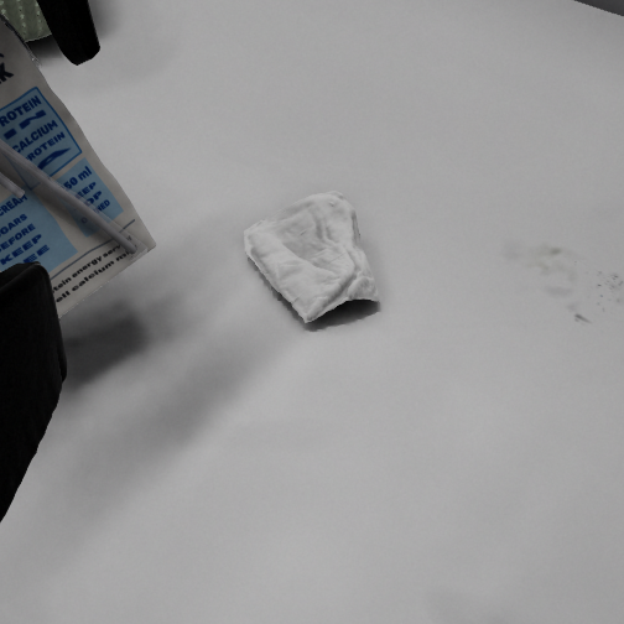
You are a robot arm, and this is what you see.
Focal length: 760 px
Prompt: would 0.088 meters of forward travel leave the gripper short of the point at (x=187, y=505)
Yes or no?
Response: yes

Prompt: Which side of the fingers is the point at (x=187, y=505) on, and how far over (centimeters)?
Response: left 6.7 centimeters

